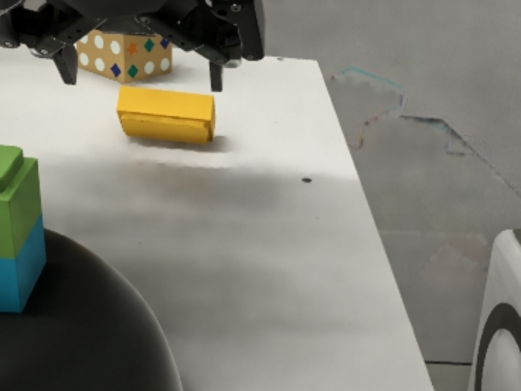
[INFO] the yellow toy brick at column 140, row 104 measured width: 3.6 centimeters.
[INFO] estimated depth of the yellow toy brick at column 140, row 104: 53.0 centimeters.
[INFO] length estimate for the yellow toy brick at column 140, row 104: 6.7 centimeters.
